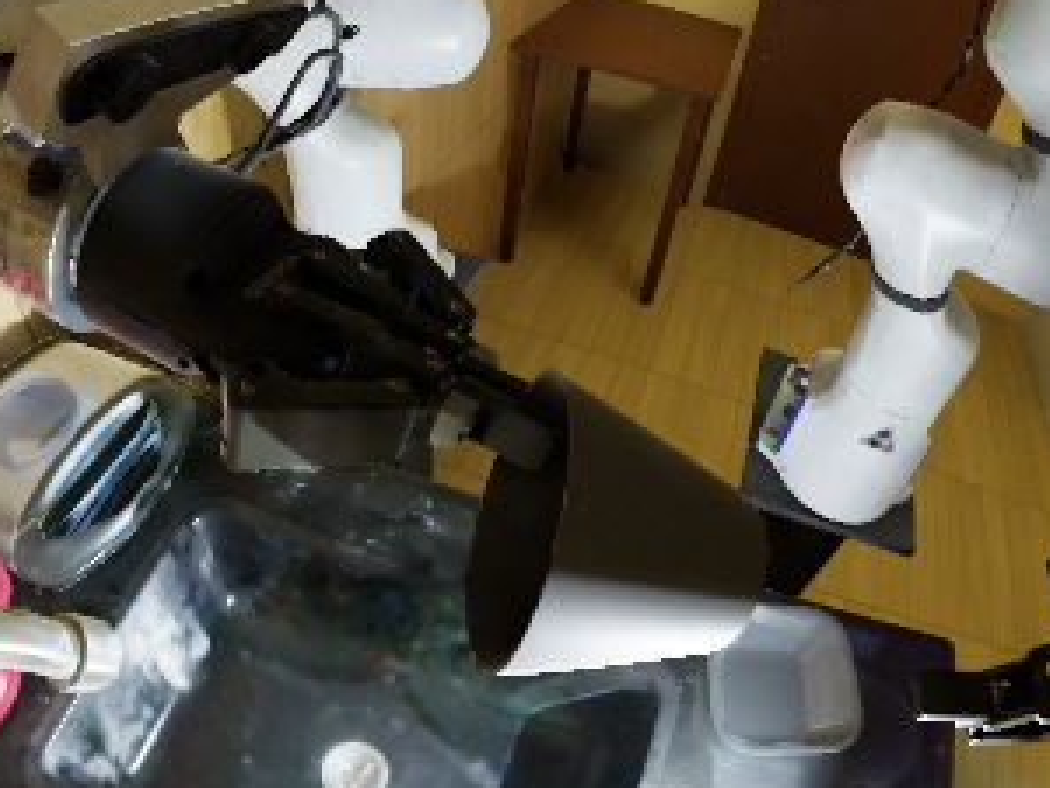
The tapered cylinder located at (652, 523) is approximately 7.1 centimeters in width.
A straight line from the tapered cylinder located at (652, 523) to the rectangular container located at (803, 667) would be 47.0 centimeters long.
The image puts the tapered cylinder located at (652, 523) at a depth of 18.5 centimeters.
